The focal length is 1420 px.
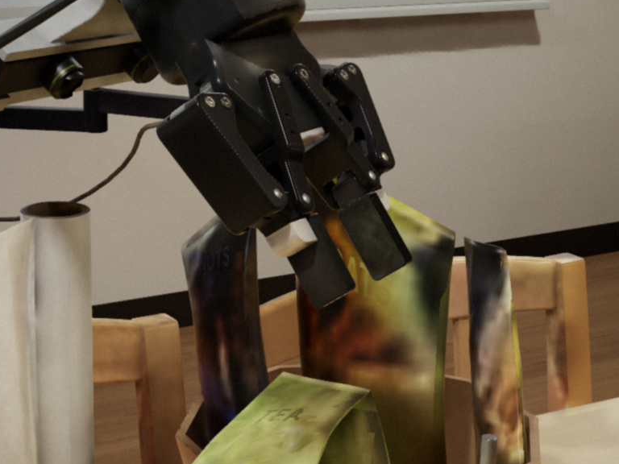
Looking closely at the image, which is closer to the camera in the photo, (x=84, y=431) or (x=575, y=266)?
(x=84, y=431)

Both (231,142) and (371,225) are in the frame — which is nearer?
(231,142)

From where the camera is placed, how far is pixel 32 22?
599mm

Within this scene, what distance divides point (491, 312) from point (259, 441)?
0.645 ft

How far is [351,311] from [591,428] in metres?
0.42

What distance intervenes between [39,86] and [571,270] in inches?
37.07

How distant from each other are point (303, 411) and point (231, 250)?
0.483 ft

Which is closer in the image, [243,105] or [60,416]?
[243,105]

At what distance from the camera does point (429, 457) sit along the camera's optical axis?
987 millimetres

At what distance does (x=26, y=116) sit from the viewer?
1592mm

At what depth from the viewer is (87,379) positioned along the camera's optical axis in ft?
3.17

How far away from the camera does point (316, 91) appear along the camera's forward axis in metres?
0.65

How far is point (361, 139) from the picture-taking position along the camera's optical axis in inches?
27.40

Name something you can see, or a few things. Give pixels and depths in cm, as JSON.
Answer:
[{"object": "light green packet", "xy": [319, 443], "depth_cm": 89.1}]

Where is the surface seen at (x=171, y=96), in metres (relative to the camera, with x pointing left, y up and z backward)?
(0.150, 0.148, -1.545)

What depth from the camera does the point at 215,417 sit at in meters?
1.01

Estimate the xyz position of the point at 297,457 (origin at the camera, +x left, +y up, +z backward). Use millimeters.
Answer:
(8, -141, -888)

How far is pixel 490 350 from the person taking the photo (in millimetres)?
981
